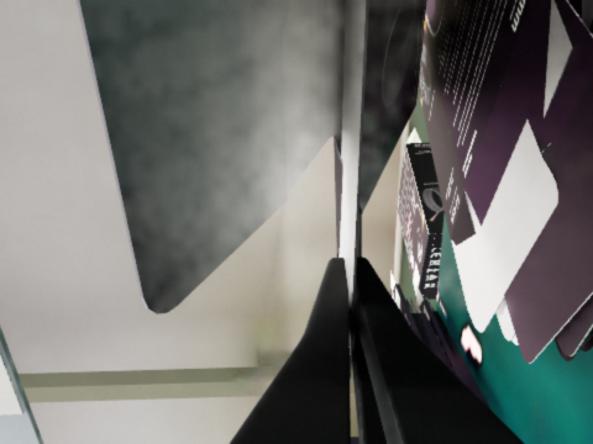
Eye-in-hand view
Given the surface at (59,196) and the flattened cardboard boxes at pixel (563,158), return the one closer to the camera. Tell me briefly.
Answer: The flattened cardboard boxes at pixel (563,158) is nearer.
What's the difference between how far the surface at (563,179) is and how far the surface at (161,24) is from the camera? Tell me briefly.
Answer: Depth difference is 8.3 cm.
Which one is deeper in the image, the surface at (37,295) or the surface at (197,434)? Tell me briefly.
Answer: The surface at (197,434) sits farther back.
Hey, which is nearer the camera, the surface at (168,435) or the surface at (257,302)? Tell me briefly.
Answer: The surface at (257,302) is the nearer one.
I'd like to know the distance between the surface at (161,24) and the flattened cardboard boxes at pixel (563,158). Tell me briefly.
Answer: Best guess: 12.3 cm.
If you stretched a string from the surface at (197,434) straight to the surface at (59,196), how long would it be? Tell me briefly.
Answer: About 65.6 cm apart.
